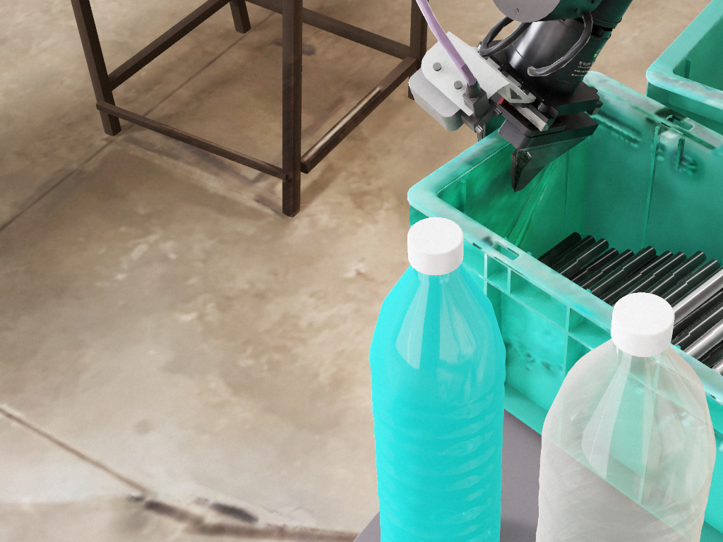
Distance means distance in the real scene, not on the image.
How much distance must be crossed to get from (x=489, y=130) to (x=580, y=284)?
0.142 meters

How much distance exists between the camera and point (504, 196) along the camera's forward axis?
1089mm

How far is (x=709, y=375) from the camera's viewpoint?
88.6 centimetres

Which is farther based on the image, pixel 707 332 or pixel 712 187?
pixel 712 187

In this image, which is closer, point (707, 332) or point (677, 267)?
point (707, 332)

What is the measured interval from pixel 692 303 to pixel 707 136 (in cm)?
14.0

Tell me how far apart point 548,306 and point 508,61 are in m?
0.173

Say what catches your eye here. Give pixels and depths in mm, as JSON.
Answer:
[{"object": "teal plastic bottle", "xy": [427, 486], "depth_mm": 873}]

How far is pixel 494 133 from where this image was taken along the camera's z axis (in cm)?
106.7

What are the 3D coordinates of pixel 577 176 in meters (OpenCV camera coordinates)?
(0.173, -0.075, 1.152)

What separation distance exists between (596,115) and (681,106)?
0.221 ft

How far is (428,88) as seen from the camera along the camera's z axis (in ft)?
3.111

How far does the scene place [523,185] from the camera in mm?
1088

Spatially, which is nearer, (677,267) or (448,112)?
(448,112)

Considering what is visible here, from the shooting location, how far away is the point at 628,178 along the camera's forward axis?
1125 millimetres

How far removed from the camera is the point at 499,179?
1073 mm

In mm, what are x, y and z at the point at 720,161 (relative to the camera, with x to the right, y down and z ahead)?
(260, -80, 1043)

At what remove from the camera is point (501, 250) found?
991 mm
